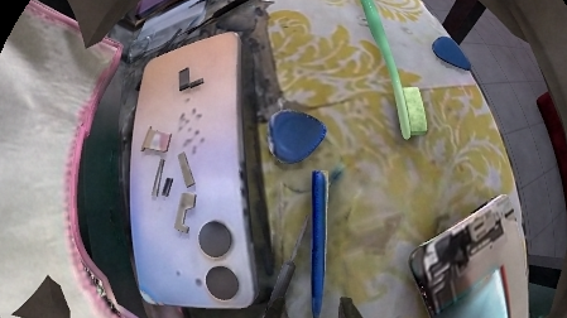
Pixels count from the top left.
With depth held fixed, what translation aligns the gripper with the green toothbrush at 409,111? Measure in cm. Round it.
5 cm right, 8 cm up
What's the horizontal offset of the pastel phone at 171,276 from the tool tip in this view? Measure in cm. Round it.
7 cm left
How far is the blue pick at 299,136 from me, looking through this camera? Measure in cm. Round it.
about 12 cm
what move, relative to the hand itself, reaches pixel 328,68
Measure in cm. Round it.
1 cm right, 10 cm up, 8 cm forward
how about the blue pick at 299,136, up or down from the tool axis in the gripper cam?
up
